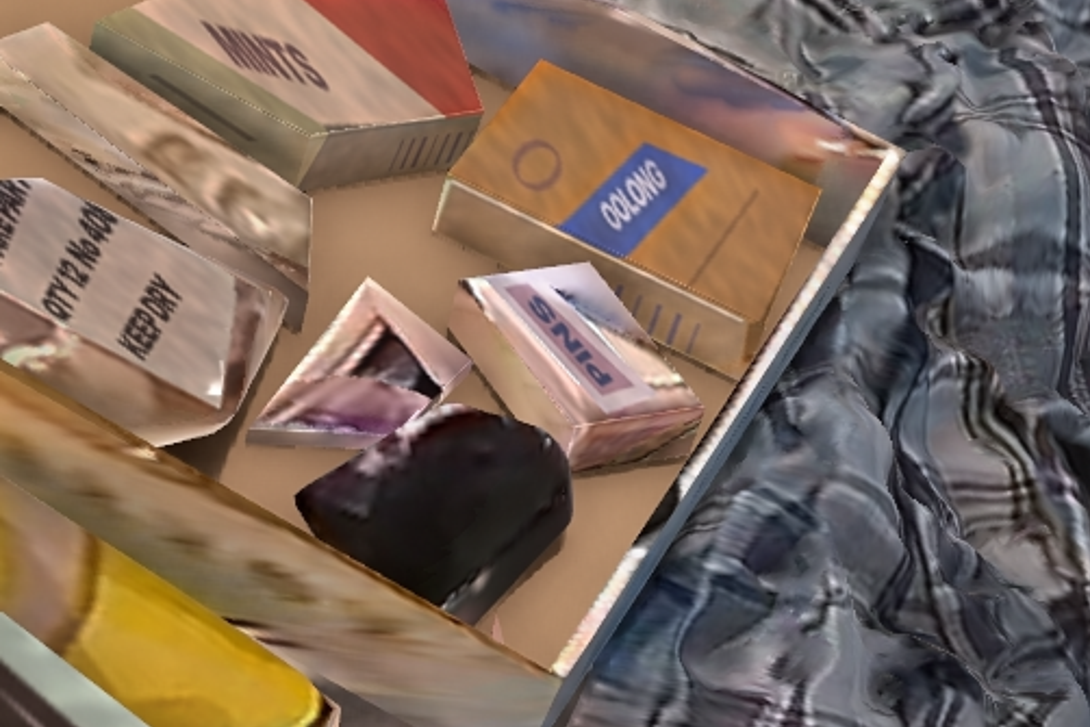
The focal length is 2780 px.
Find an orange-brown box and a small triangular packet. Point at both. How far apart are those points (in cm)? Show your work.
Orange-brown box: pixel (711, 250), depth ≈ 66.2 cm
Small triangular packet: pixel (378, 354), depth ≈ 63.8 cm
Difference across the image ≈ 8.1 cm
Depth difference = 66.2 - 63.8 = 2.4 cm
Total distance = √(difference across the image² + depth difference²) = √(8.1² + 2.4²) = 8.4 cm
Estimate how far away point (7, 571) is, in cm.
56.4
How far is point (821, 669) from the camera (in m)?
0.614
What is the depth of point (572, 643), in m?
0.569
